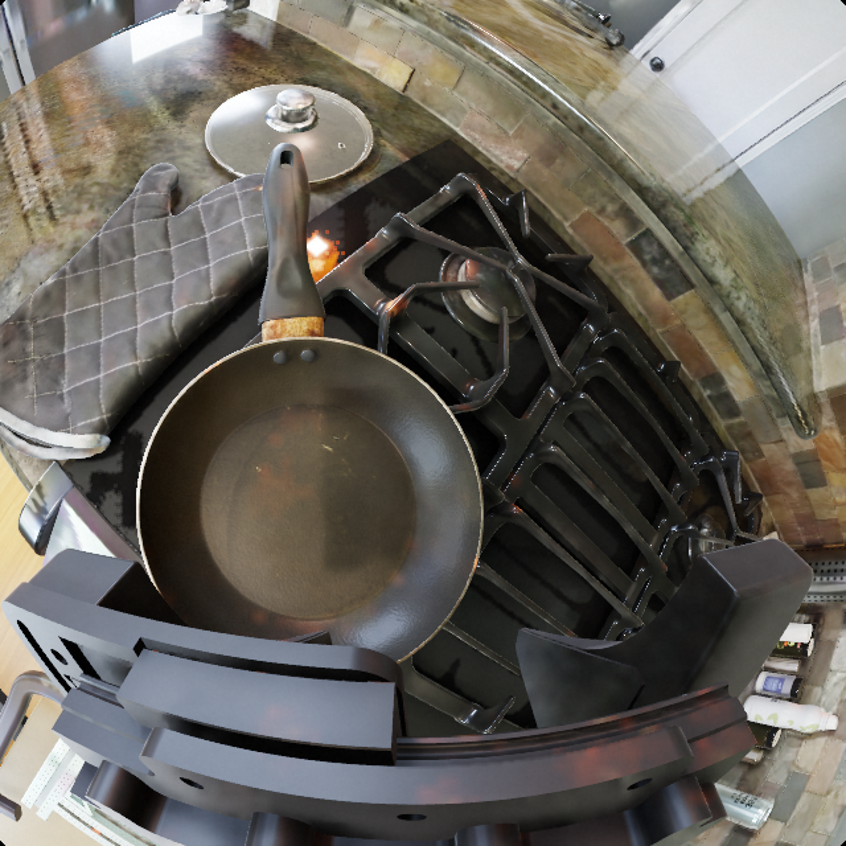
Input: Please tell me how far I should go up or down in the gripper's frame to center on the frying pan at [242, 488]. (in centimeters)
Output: Up 1.1 centimetres
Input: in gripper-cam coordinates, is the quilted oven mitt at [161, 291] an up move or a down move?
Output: Up
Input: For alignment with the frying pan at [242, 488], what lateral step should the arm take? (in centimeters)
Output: Left 11.1 centimetres
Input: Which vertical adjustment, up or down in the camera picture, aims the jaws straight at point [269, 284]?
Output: Up
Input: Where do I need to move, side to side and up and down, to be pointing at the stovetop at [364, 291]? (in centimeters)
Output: Left 4.8 centimetres, then up 12.1 centimetres
